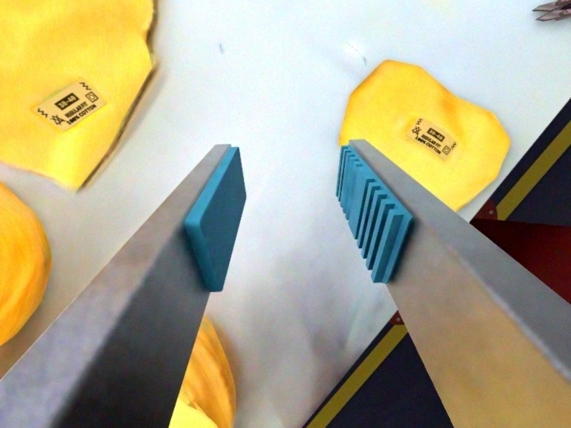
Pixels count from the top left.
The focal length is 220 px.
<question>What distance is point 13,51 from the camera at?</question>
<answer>~18.3 cm</answer>
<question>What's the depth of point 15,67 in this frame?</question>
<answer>~18.8 cm</answer>
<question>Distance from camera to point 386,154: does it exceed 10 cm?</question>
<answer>yes</answer>
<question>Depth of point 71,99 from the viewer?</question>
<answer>~22.1 cm</answer>
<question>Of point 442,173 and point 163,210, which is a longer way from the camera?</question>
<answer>point 442,173</answer>
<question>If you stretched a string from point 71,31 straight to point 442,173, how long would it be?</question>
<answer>~39.4 cm</answer>
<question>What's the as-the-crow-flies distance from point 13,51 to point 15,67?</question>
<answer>~1.2 cm</answer>
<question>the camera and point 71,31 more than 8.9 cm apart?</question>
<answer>yes</answer>
